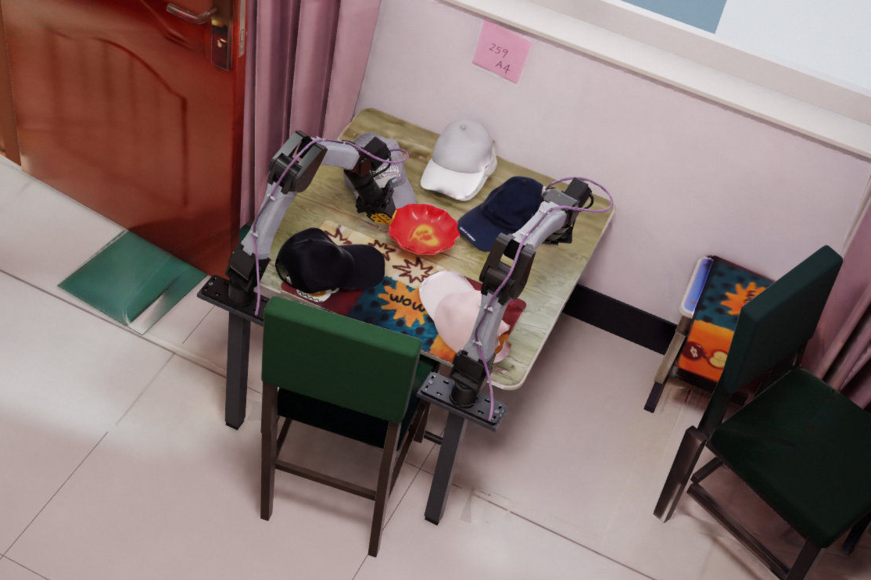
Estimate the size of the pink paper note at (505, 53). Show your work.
Actual size ~ 14.5 cm
Opposite edges: (477, 40), (525, 62)
Size in the image = sqrt((525 - 477)**2 + (62 - 40)**2) = 53 px
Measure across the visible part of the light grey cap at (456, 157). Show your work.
Actual size ~ 15.6 cm
Opposite edges: (434, 148), (485, 169)
Size in the image = sqrt((485 - 434)**2 + (169 - 148)**2) = 55 px
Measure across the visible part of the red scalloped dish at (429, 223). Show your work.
Actual size ~ 18.5 cm
Opposite edges: (388, 229), (457, 229)
Size in the image = 457 - 388 = 69 px
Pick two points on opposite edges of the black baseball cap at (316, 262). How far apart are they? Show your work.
Actual size ~ 27.6 cm
Opposite edges: (279, 250), (379, 283)
Size in the image = sqrt((379 - 279)**2 + (283 - 250)**2) = 105 px
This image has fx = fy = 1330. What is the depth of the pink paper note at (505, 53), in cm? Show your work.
Depth = focal length * actual size / size in the image = 1330 * 14.5 / 53 = 363.9 cm
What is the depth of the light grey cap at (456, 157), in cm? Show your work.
Depth = focal length * actual size / size in the image = 1330 * 15.6 / 55 = 377.2 cm
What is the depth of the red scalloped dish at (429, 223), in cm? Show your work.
Depth = focal length * actual size / size in the image = 1330 * 18.5 / 69 = 356.6 cm
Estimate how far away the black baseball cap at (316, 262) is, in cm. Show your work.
Depth = focal length * actual size / size in the image = 1330 * 27.6 / 105 = 349.6 cm
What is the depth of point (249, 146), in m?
4.004
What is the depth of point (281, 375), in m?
3.073
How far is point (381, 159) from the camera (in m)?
3.366
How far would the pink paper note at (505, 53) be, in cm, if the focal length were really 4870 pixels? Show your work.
Depth = focal length * actual size / size in the image = 4870 * 14.5 / 53 = 1332.4 cm
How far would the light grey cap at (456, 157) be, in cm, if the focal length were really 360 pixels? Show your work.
Depth = focal length * actual size / size in the image = 360 * 15.6 / 55 = 102.1 cm
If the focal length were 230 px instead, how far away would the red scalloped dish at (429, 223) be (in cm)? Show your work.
Depth = focal length * actual size / size in the image = 230 * 18.5 / 69 = 61.7 cm
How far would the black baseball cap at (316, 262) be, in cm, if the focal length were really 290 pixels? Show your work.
Depth = focal length * actual size / size in the image = 290 * 27.6 / 105 = 76.2 cm
